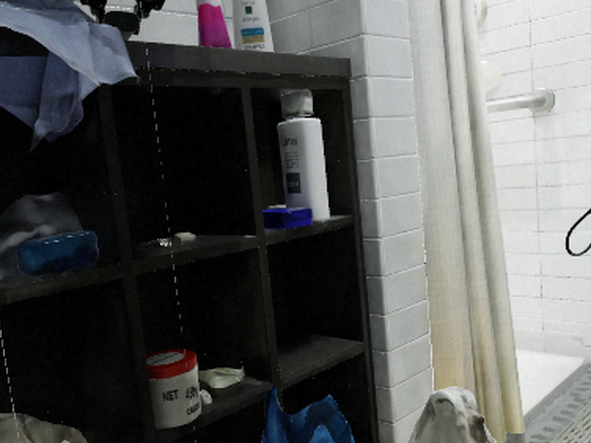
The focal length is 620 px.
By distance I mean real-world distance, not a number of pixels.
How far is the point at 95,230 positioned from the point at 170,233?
0.893ft

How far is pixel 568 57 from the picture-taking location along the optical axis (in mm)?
1947

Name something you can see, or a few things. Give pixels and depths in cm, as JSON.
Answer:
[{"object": "blue rounded block", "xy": [82, 244], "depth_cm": 77.8}]

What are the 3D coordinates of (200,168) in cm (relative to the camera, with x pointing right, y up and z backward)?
(-16.5, 9.0, -106.7)

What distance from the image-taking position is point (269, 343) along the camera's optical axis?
1.01m

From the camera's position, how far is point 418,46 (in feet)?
4.15

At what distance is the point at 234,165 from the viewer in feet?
3.30

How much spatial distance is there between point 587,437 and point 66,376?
1.24 m

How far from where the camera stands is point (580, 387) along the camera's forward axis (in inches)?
71.79

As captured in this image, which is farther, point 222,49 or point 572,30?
point 572,30

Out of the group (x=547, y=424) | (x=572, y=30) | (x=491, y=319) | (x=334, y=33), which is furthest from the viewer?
(x=572, y=30)

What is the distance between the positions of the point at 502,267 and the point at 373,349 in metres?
0.39

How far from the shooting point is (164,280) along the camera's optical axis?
109.8 centimetres

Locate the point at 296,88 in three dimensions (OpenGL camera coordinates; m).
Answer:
(0.000, 0.225, -1.065)

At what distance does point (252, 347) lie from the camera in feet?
3.40

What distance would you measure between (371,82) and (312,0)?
0.21 meters

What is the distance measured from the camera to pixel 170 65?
867mm

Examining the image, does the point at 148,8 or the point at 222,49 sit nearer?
the point at 148,8
